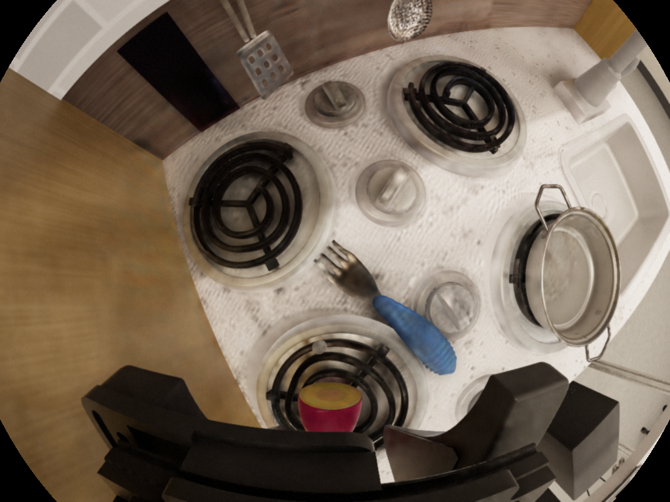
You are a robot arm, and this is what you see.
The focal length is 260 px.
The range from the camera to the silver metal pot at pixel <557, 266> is 5.8 inches.
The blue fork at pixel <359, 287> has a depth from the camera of 7.1 inches.
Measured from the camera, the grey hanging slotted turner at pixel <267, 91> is 5.8 inches away.
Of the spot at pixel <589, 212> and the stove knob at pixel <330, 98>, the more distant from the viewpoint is the stove knob at pixel <330, 98>.
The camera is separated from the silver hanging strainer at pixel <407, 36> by 5.3 inches.
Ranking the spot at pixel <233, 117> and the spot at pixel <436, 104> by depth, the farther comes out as the spot at pixel <233, 117>.
